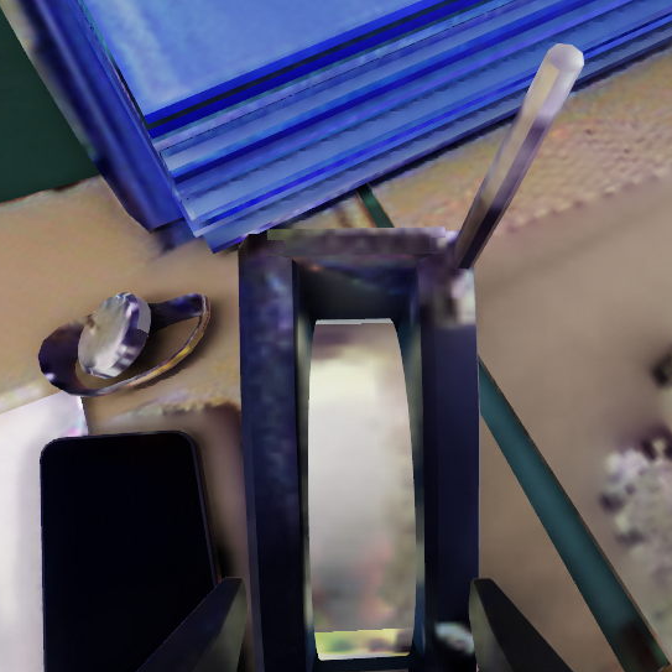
In terms of depth, which comes first from the camera: the slender faceted rod at pixel (472, 241) or pixel (581, 58)? Answer: pixel (581, 58)
What depth does the camera see pixel (201, 60) at? Answer: ~190mm
Checking: how far is pixel (235, 258) from my camera right now? Answer: ~240mm
Could you estimate how far pixel (181, 99) is from the camera? Answer: ~185mm
Say whether pixel (331, 670) sits closer to the lens than pixel (479, 303) does. Answer: yes
